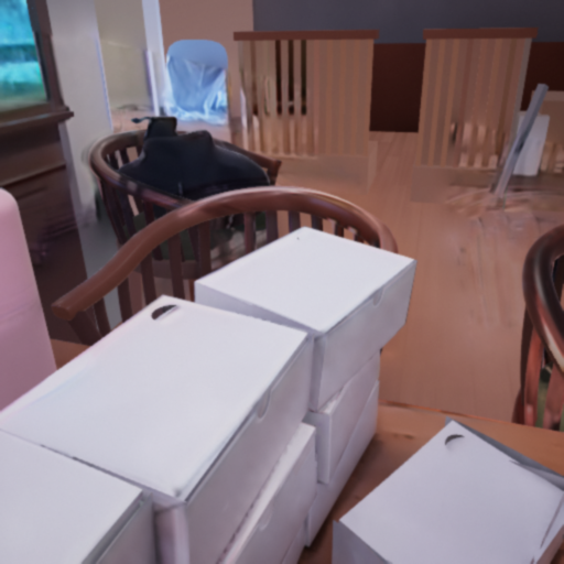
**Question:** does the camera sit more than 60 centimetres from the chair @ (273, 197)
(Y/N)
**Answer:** Y

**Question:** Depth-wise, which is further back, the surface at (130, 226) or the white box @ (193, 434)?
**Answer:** The surface at (130, 226) is the more distant one.

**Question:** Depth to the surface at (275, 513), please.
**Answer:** Around 34.2 centimetres.

